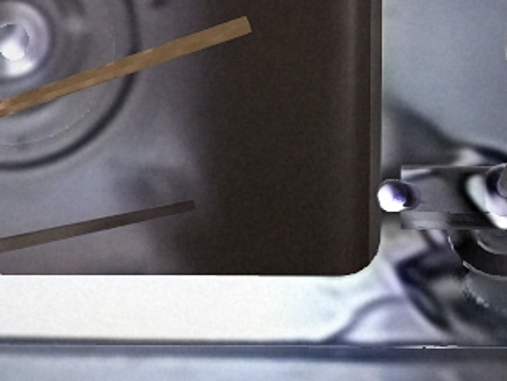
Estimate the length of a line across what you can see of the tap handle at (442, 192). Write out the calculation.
Real size ≈ 2.1 cm
Edge pixels: (442, 166), (442, 229)
Size in pixels = 229 − 166 = 63 px
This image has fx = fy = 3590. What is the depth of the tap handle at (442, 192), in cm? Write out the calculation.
Distance from the camera = focal length × real size / size in pixels = 3590 × 2.1 / 63 = 119.7 cm
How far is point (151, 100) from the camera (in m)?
1.49
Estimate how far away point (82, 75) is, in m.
1.48
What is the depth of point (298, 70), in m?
1.50
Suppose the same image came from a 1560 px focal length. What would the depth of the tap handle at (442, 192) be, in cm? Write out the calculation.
Distance from the camera = focal length × real size / size in pixels = 1560 × 2.1 / 63 = 52.0 cm
